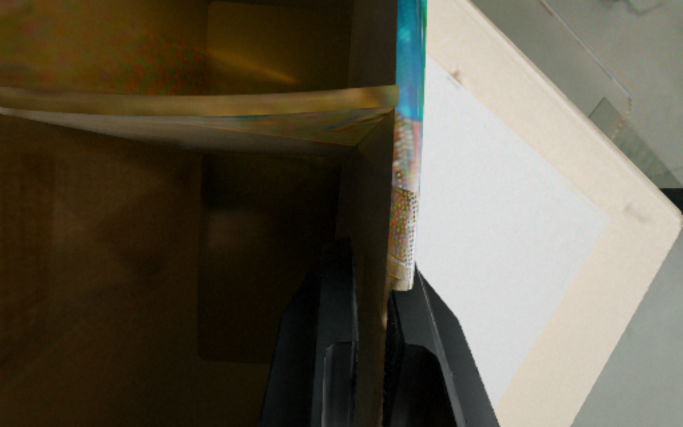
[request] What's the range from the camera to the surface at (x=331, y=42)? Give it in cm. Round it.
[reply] 21 centimetres.
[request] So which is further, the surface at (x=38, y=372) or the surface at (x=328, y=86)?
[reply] The surface at (x=328, y=86).
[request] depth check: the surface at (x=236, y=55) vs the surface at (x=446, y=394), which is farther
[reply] The surface at (x=236, y=55).
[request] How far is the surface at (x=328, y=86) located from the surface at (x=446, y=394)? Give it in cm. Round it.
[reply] 20 centimetres.
